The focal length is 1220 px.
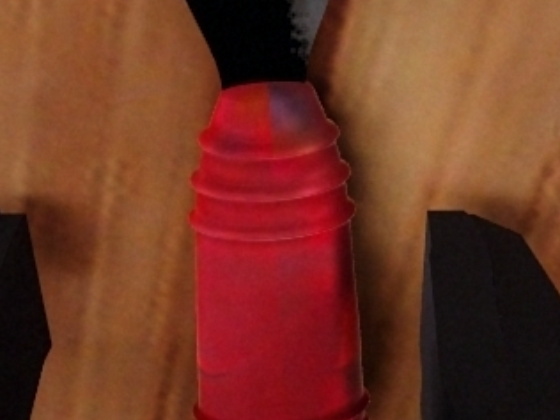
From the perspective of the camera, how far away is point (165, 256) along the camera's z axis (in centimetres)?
16.5

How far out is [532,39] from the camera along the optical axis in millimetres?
147

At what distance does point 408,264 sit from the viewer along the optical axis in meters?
0.167

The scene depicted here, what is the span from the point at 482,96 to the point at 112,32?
0.046 meters

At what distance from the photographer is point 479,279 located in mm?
132

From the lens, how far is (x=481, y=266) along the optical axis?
0.438 ft

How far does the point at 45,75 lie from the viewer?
0.486ft

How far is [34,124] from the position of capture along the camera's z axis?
152 mm

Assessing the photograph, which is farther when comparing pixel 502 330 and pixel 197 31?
pixel 197 31

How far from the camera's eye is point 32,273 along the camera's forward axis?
0.153m

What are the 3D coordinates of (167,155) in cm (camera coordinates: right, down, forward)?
(-1.4, -0.7, 15.6)

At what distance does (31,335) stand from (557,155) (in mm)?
70

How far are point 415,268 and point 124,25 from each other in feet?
0.173

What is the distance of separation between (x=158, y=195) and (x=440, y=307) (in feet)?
0.155

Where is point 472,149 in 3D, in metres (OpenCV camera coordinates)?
(0.025, -0.008, 0.156)

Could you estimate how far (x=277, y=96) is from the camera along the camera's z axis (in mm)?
139

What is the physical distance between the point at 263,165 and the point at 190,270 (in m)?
0.031

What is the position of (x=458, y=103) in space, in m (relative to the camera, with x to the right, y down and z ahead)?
(0.022, -0.013, 0.152)
